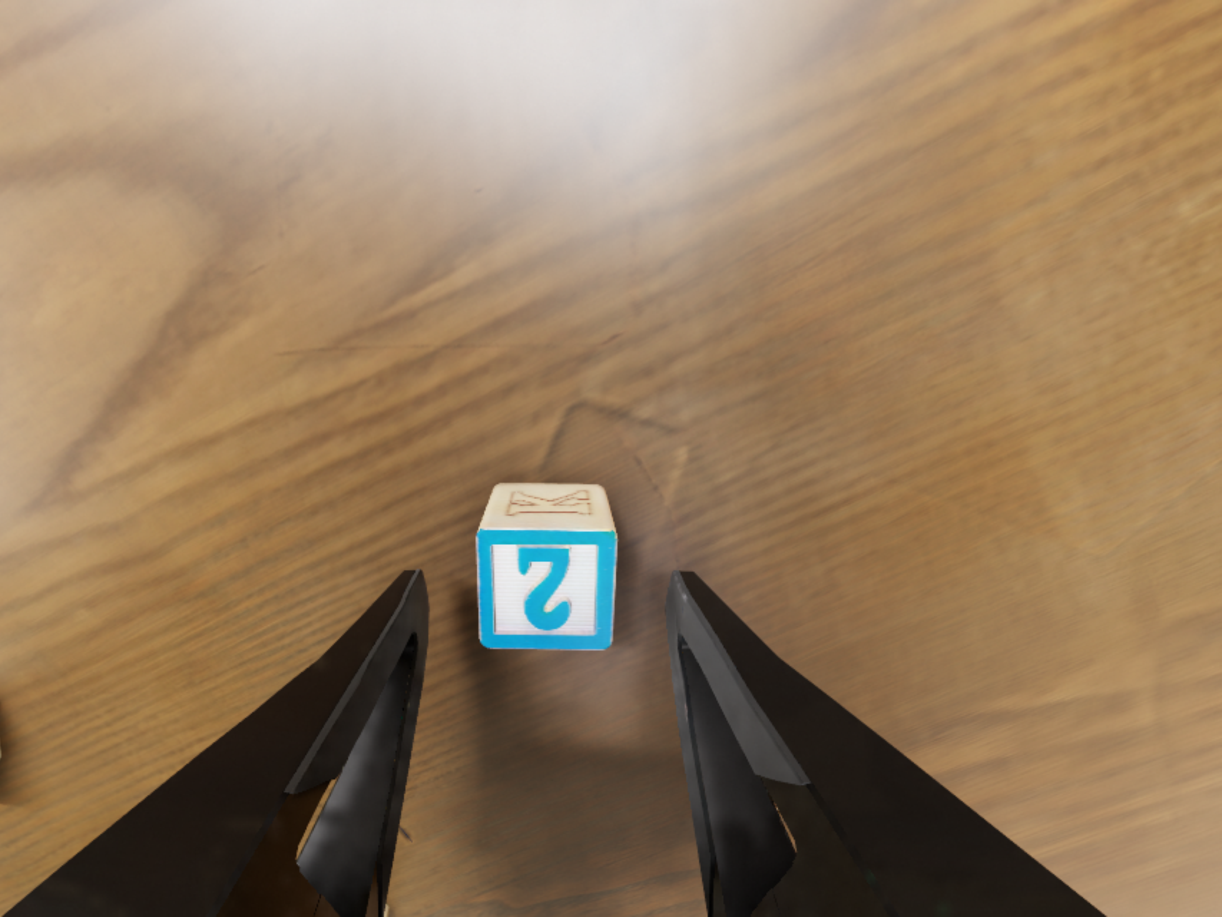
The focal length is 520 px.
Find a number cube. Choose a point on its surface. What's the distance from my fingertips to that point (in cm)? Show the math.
Where the fingertips would meet: at (547, 585), depth ≈ 12.2 cm
Number cube: at (523, 576), depth ≈ 11.3 cm
Ahead = object depth − fingertip depth = 11.3 − 12.2 = -0.9 cm
Right of the fingertips ≈ -0.5 cm
Down from the fingertips ≈ -0.4 cm
Straight-line distance = √(ahead² + right² + down²) = √((-0.9)² + (-0.5)² + (-0.4)²) = 1.1 cm
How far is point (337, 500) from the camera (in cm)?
13.9
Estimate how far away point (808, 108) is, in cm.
11.3
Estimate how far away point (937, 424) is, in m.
0.132
